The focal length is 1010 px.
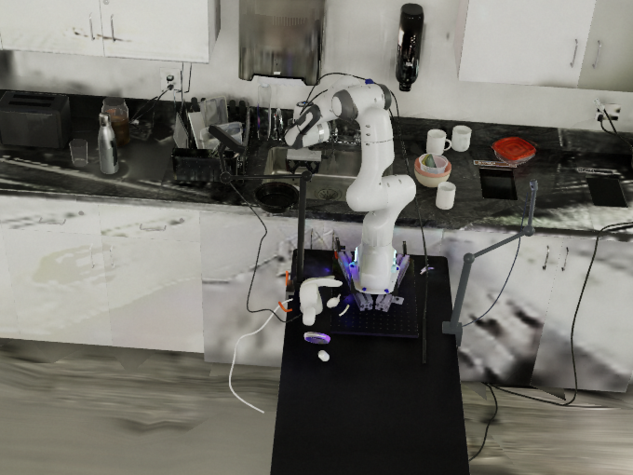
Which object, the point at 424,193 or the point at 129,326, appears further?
the point at 129,326

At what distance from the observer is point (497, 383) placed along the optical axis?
4418mm

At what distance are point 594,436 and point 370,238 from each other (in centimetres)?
139.5

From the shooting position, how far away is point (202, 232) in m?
4.024

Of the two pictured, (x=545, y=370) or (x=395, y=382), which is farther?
(x=545, y=370)

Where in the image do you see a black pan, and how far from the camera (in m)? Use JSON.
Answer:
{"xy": [280, 194], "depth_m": 3.999}

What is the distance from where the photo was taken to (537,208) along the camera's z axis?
399.8 cm

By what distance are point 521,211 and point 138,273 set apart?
1.576m

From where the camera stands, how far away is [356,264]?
12.114ft

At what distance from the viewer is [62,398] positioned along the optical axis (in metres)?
4.242

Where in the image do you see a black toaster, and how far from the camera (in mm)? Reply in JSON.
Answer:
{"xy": [28, 127], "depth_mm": 4138}

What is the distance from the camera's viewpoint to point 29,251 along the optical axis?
4138 millimetres

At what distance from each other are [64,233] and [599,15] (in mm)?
2228

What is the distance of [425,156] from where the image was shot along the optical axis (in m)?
4.055

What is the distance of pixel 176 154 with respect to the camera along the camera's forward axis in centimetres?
395.8

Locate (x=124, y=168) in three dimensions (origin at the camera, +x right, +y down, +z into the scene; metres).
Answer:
(-0.781, -0.282, 4.110)

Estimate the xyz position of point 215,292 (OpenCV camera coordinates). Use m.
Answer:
(-0.420, 0.230, 4.202)

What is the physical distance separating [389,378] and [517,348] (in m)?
1.109
